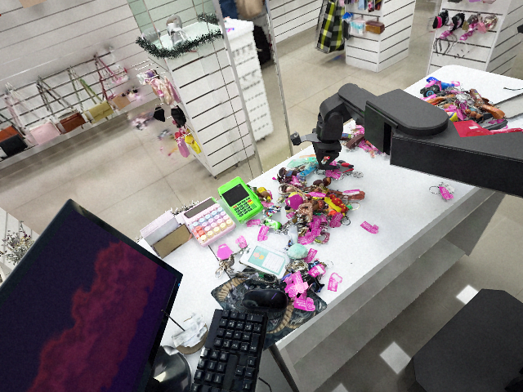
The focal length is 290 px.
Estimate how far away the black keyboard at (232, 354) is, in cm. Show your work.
True size ≈ 12.4 cm
Endpoints: (201, 349), (261, 359)
Apparent size = √((261 − 201)² + (359 − 349)²) = 61 px
Distance from the camera = focal length × true size ÷ apparent size = 290 × 12.4 ÷ 61 = 59.0 cm
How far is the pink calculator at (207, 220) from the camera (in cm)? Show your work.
True size ≈ 11.1 cm
Endpoints: (191, 231), (224, 210)
Apparent size = √((224 − 191)² + (231 − 210)²) = 39 px
Distance from the camera = focal length × true size ÷ apparent size = 290 × 11.1 ÷ 39 = 82.5 cm
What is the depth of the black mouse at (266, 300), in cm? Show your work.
True size ≈ 10.5 cm
Endpoints: (241, 300), (287, 300)
Apparent size = 287 − 241 = 46 px
Distance from the camera = focal length × true size ÷ apparent size = 290 × 10.5 ÷ 46 = 66.2 cm
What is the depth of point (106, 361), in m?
0.461
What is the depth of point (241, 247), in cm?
78.6
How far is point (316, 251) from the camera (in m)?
0.729
